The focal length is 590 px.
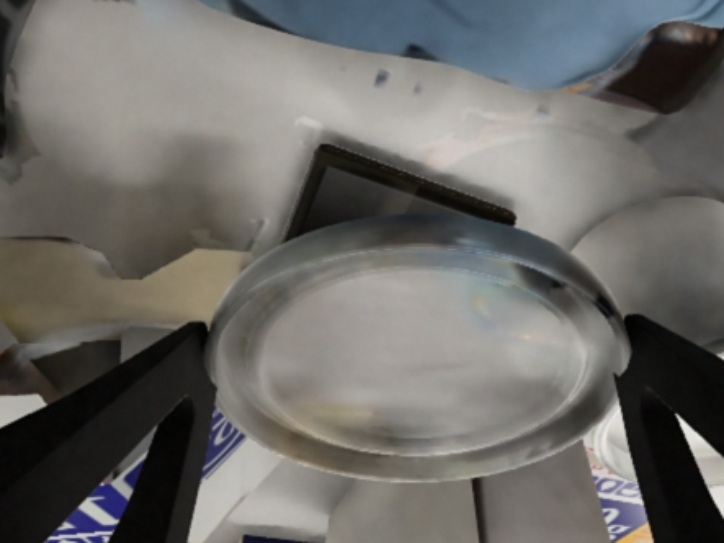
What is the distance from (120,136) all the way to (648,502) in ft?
0.612

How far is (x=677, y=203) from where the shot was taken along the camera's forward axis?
0.202 metres

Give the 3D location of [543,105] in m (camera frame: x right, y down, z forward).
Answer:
(0.058, -0.052, 0.187)

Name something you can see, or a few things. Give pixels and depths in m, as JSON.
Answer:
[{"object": "translucent lid", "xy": [507, 388], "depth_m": 0.127}]

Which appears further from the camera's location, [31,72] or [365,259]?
[31,72]

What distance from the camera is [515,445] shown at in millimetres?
143

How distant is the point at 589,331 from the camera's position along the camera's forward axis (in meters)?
0.111

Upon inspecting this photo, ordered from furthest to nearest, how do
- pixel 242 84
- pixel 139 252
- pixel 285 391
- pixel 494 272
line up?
pixel 139 252 → pixel 242 84 → pixel 285 391 → pixel 494 272

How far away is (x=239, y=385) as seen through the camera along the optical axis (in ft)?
0.427

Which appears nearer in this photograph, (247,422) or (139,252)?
(247,422)

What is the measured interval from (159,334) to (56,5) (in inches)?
4.42

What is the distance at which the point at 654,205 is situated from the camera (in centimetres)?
20.5

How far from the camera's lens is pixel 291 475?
1.208 feet

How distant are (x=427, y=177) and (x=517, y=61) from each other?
5.4 cm

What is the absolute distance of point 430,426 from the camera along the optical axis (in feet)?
0.461

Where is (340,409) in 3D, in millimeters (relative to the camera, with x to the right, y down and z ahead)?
(-5, 32, 137)

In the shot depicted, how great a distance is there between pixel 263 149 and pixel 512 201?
0.089m

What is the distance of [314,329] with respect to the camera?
116 mm
